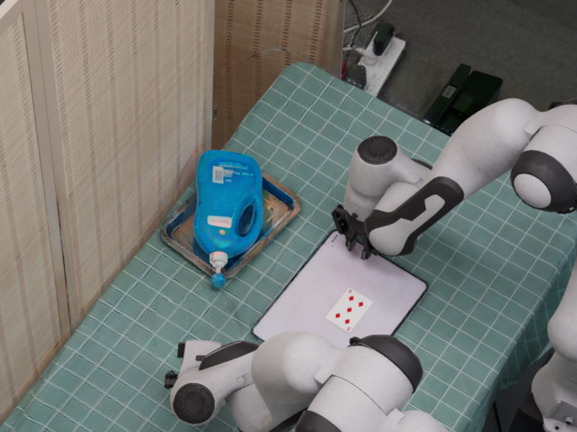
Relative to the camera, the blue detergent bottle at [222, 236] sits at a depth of 2.99m.
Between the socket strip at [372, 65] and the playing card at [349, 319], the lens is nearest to the playing card.
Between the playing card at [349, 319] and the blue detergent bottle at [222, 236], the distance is 0.29m.
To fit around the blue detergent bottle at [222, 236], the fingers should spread 0.14m.
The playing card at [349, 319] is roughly 0.06m across.
